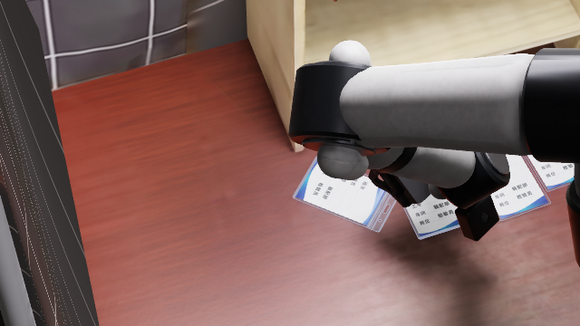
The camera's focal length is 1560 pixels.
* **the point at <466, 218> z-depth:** 1.72 m
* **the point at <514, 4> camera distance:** 1.95 m
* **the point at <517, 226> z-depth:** 1.89 m
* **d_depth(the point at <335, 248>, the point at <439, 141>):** 0.64 m
